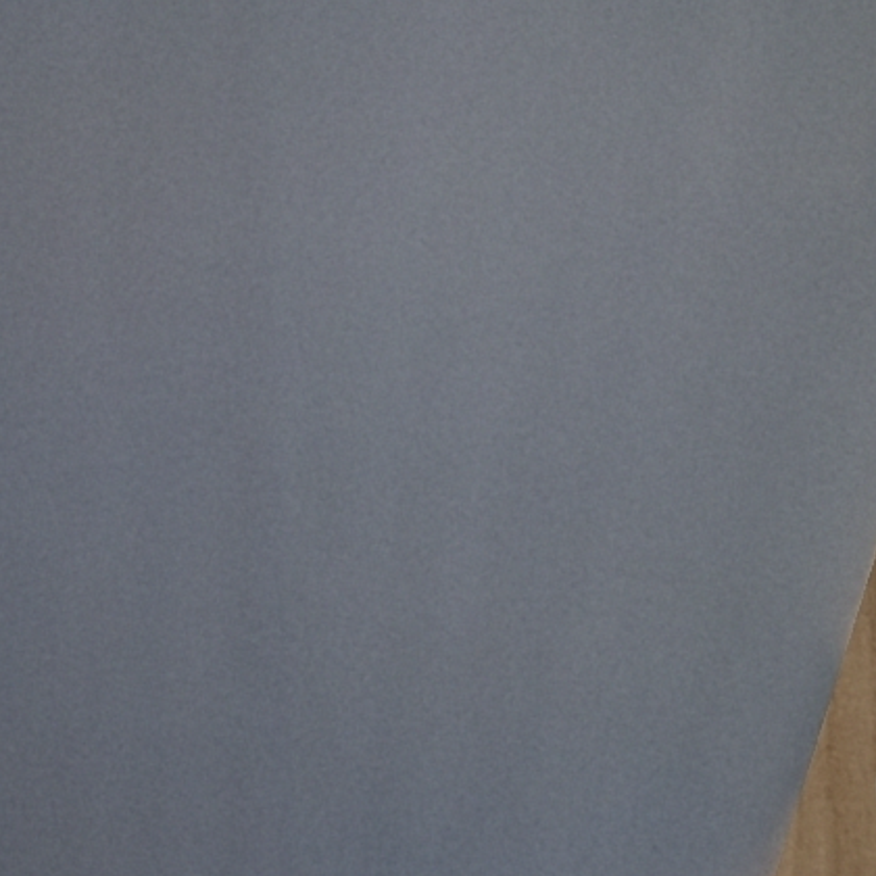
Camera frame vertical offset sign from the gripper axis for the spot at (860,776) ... Down.
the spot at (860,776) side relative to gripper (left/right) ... Right.
